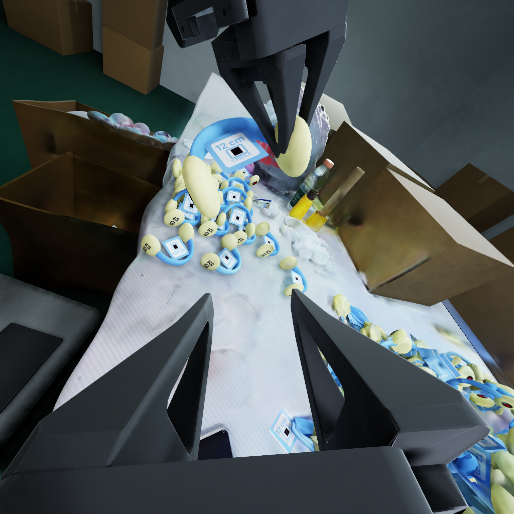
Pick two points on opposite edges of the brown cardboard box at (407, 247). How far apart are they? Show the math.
True size ≈ 53.6 cm
Edge pixels: (353, 197), (458, 294)
Apparent size = √((458 - 353)² + (294 - 197)²) = 143 px
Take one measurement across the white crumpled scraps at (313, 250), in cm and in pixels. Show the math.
True size ≈ 22.3 cm
Edge pixels: (283, 223), (333, 268)
Apparent size = √((333 - 283)² + (268 - 223)²) = 67 px
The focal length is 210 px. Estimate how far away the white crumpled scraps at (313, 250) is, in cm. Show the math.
Depth = focal length × true size / apparent size = 210 × 22.3 / 67 = 69.9 cm
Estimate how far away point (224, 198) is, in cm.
65.6
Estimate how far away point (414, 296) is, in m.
0.80
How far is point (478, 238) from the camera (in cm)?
72.5
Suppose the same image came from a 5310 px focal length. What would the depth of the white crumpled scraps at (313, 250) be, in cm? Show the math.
Depth = focal length × true size / apparent size = 5310 × 22.3 / 67 = 1767.4 cm
